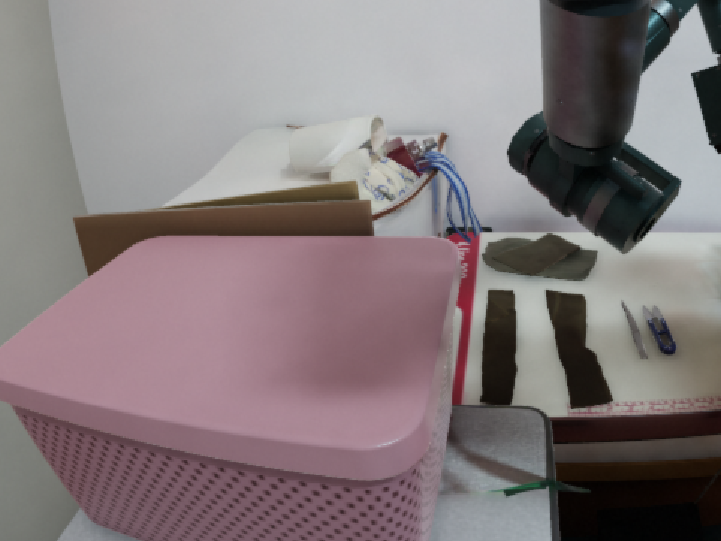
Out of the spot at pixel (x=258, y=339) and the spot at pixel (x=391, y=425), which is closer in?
The spot at pixel (x=391, y=425).

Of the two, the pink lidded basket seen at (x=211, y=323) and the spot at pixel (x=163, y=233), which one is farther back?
The spot at pixel (x=163, y=233).

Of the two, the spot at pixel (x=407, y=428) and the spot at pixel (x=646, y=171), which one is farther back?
The spot at pixel (x=646, y=171).

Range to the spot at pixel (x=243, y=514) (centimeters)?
About 33.1 cm.

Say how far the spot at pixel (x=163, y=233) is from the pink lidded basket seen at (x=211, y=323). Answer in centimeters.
About 24.9 cm.

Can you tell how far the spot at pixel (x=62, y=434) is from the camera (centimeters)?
About 35.1 cm.

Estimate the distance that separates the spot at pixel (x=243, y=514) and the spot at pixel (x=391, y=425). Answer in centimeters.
About 14.3 cm.

